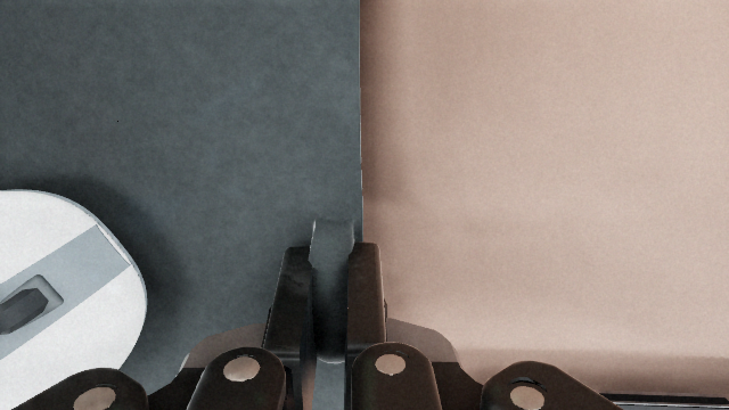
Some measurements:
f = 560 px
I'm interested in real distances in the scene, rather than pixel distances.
For the log: distance between the point at 313,59 and the point at 390,178? Round it. Tell me briefly.
Roughly 3 centimetres in a straight line.
Estimate how far the point at 546,244 lies from the point at 369,5 in the physical scene. Round it. Tell me briefly.
roughly 7 centimetres
Report the point-to-point distance between the point at 599,181 and the point at 398,312. Round it. Tell me briefly.
Looks like 6 centimetres.
Estimate how far from the lens the point at 313,59 is. Round it. Answer in a sentence.
I'd estimate 11 centimetres.
Where along the depth axis is the point at 390,178, counting from the camera? Round it. Answer in a sentence.
I'd estimate 13 centimetres.
Distance of the point at 398,312 from camera < 6 centimetres? Reply YES or NO.
NO
